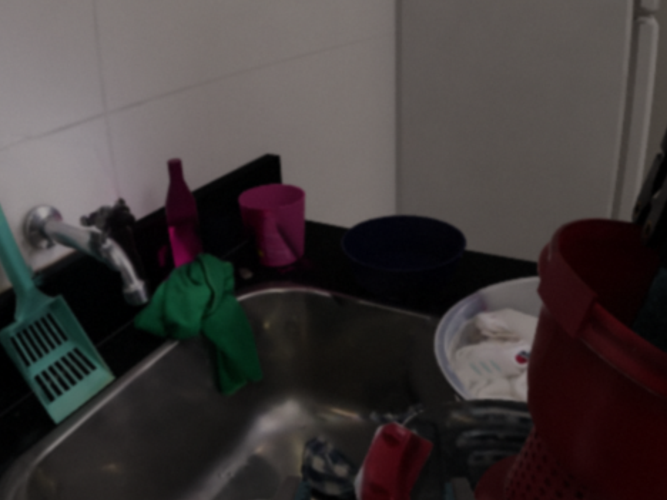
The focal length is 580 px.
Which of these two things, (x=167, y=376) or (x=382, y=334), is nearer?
(x=167, y=376)

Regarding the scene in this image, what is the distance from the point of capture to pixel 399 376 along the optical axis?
732mm

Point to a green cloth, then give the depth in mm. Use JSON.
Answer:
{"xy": [205, 282], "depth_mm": 712}

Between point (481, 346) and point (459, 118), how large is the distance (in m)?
0.879

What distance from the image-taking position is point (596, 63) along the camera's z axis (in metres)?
1.092

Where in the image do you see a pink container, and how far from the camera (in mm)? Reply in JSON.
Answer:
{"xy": [281, 225], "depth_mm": 789}

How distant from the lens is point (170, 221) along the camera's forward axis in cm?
70.9

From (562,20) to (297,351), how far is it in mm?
873

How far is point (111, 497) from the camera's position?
577 mm

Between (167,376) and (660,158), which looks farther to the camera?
(167,376)

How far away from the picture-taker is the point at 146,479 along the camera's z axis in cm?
62.3

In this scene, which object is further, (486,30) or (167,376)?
(486,30)

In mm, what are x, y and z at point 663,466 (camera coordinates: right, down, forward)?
(73, 51, 110)

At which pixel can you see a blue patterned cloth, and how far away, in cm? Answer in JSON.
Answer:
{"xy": [337, 482], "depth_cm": 69.1}

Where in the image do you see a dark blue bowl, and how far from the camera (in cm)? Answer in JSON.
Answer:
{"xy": [401, 251], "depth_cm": 82.6}

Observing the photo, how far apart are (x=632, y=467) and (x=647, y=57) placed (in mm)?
1176

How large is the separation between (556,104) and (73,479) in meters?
1.144

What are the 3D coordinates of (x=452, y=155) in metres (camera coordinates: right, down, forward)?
(0.286, -0.225, 1.354)

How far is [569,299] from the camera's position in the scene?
124 mm

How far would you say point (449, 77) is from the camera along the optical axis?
127.2 cm

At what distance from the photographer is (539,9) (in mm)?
1102
